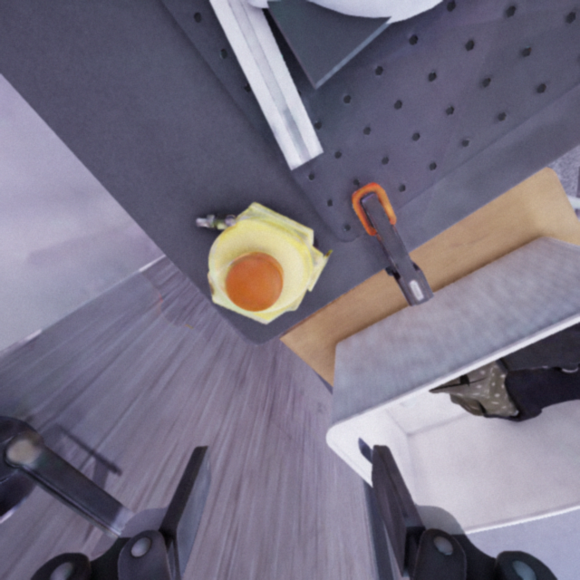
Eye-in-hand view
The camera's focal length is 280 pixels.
- please estimate depth for the silver aluminium profiles near x=254, y=53
(in mm) Use a full sentence.
- The silver aluminium profiles near x=254, y=53 have a depth from the camera of 180mm.
- Which is farther out, the emergency stop button near x=246, y=261 or the clamp near x=377, y=210? Use a full sentence.
- Looking at the emergency stop button near x=246, y=261 and the clamp near x=377, y=210, the one further back is the clamp.
- Tell me the distance from the camera to the spot at x=436, y=177. (in mm) Use a full sentence.
- The range from the camera to the spot at x=436, y=177 is 214mm.
- Is the spot at x=100, y=329 nearer to the point the photo was taken from than the spot at x=309, y=455? (yes/no)
- yes
- please estimate depth for the spot at x=226, y=264
(in mm) Use a full sentence.
- The estimated depth of the spot at x=226, y=264 from the camera is 194mm.
